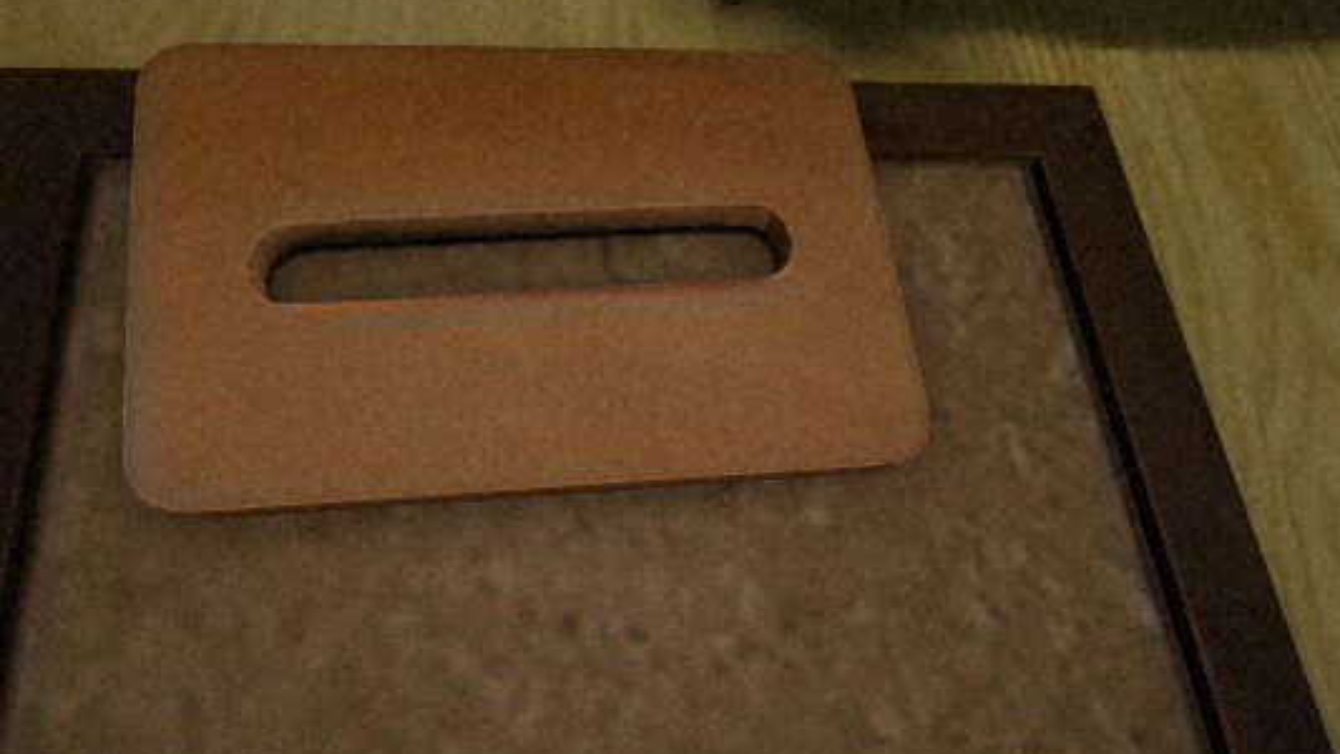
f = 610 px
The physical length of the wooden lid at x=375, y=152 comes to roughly 17.6 centimeters.
